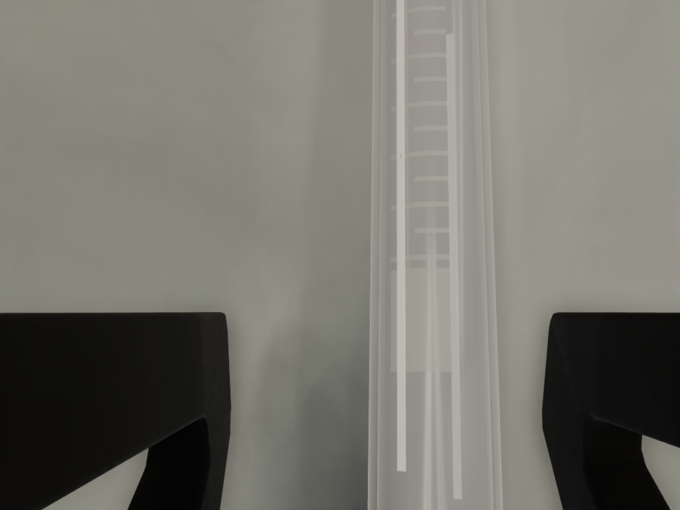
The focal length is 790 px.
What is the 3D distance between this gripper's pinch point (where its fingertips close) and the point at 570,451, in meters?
0.02

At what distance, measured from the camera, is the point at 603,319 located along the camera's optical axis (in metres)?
0.07

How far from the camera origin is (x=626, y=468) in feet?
0.25

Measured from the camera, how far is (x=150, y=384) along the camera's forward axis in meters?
0.06

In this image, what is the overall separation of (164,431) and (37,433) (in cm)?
2.3

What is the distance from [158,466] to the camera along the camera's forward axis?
76 mm

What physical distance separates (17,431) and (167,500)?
0.131 ft

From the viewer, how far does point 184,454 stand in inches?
3.03

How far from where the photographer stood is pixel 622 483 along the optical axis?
7.5cm

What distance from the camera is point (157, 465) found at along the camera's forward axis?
0.251 ft

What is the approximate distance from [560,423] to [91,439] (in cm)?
5.5

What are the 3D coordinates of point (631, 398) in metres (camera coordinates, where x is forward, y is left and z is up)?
(0.065, -0.024, -0.012)

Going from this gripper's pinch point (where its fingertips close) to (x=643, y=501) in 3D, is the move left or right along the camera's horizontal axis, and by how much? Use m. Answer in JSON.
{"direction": "right", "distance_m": 0.023}

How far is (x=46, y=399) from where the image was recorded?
0.129ft

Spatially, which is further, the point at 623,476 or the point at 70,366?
the point at 623,476

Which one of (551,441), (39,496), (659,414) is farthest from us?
(551,441)

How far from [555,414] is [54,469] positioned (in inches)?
2.38

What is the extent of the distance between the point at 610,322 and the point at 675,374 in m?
0.01

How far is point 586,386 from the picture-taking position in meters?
0.08

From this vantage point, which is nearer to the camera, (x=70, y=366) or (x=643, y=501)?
(x=70, y=366)

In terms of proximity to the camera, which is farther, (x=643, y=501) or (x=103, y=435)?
(x=643, y=501)

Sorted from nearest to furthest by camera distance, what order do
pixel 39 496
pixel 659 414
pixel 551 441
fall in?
pixel 39 496 → pixel 659 414 → pixel 551 441

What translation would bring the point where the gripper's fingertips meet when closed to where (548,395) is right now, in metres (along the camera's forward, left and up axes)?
(-0.002, -0.018, -0.003)

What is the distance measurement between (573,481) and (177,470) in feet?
0.13

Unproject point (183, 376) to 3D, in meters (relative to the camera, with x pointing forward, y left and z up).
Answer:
(0.066, 0.013, -0.010)

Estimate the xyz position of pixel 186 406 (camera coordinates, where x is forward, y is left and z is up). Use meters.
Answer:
(0.067, 0.013, -0.013)
